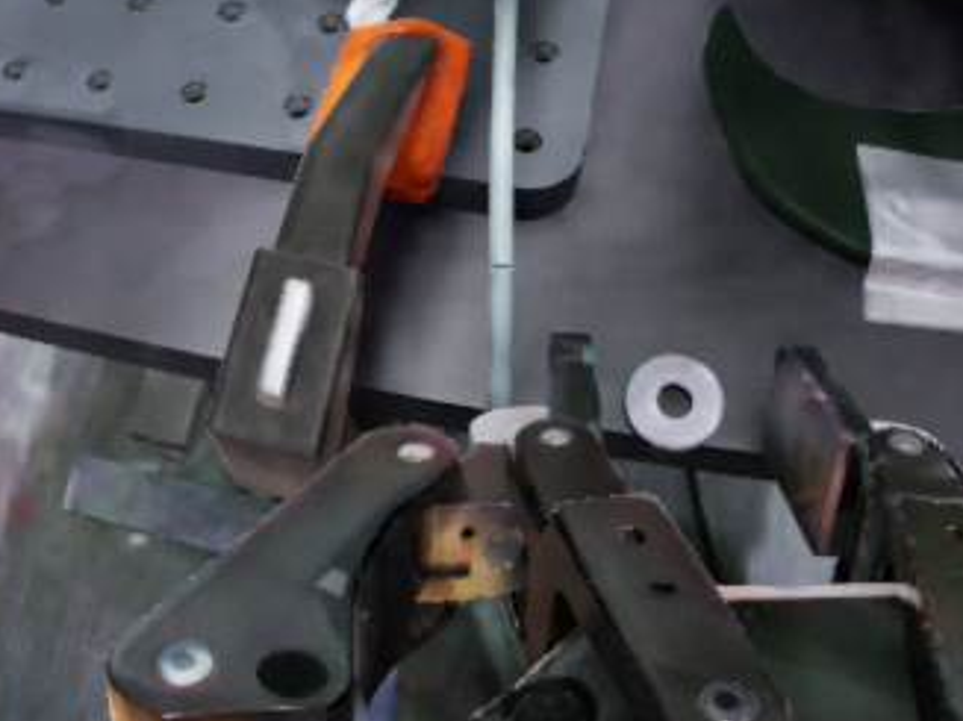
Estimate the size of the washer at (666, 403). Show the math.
Actual span ~ 2.1 cm
Edge pixels: (621, 403), (724, 403)
Span in the image = 724 - 621 = 103 px
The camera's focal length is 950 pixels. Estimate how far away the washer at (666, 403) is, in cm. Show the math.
Depth = focal length * actual span / span in the image = 950 * 2.1 / 103 = 19.4 cm
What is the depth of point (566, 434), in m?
0.124
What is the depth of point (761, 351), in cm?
18.9
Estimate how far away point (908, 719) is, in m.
0.073
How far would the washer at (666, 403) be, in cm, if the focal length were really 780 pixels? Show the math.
Depth = focal length * actual span / span in the image = 780 * 2.1 / 103 = 15.9 cm
